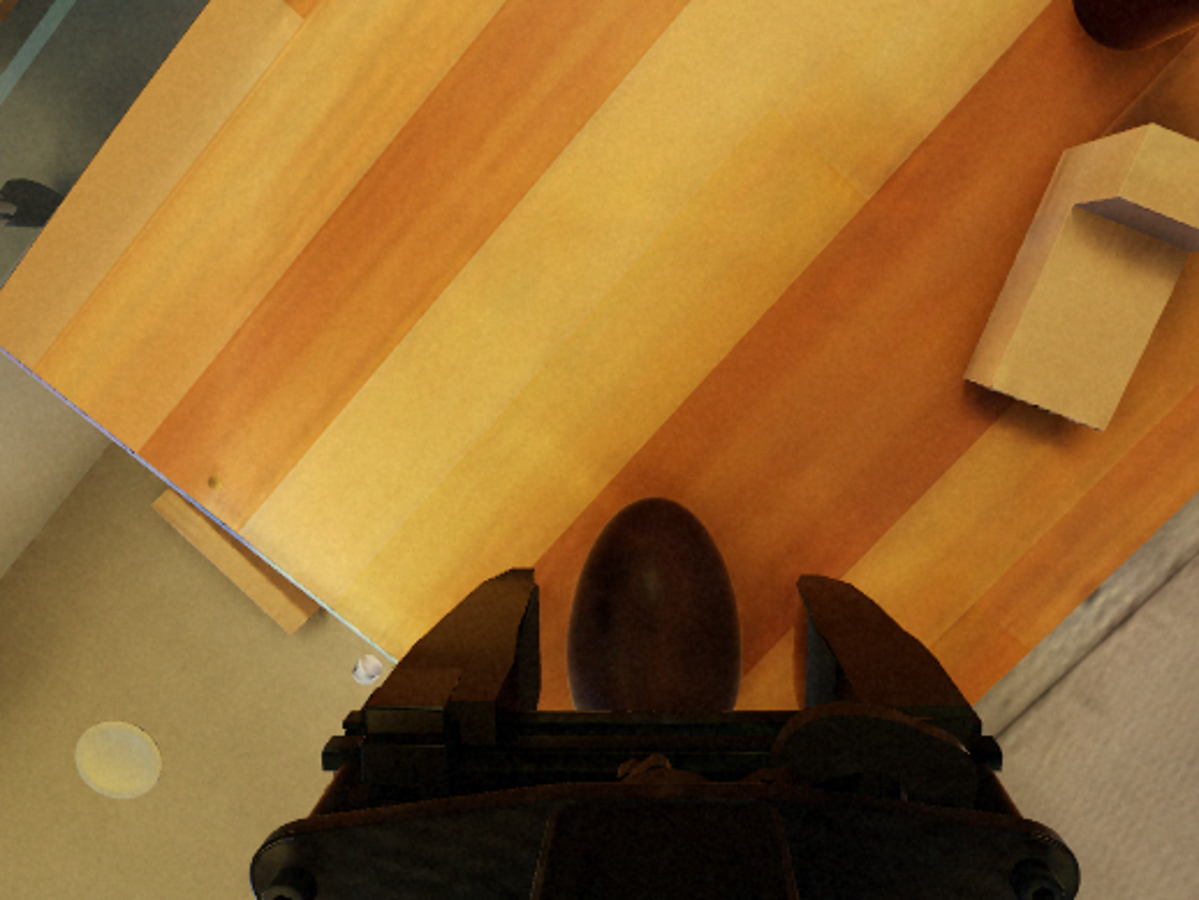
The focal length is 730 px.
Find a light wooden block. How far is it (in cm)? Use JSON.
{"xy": [1077, 262], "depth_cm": 15.5}
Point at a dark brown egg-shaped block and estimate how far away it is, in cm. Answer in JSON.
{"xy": [637, 577], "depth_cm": 14.7}
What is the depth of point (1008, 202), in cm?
16.9
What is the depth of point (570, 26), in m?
0.162
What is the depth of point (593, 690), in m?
0.148
